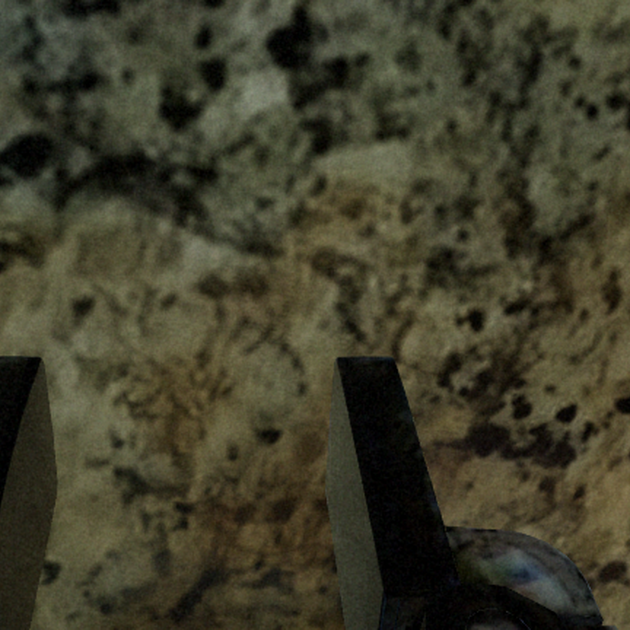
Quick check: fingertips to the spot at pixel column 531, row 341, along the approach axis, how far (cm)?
I'd say 8.1 cm.
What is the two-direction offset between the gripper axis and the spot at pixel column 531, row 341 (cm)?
It's 7.4 cm right and 4.2 cm down in the gripper's frame.
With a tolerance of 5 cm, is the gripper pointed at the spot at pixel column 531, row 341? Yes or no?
No
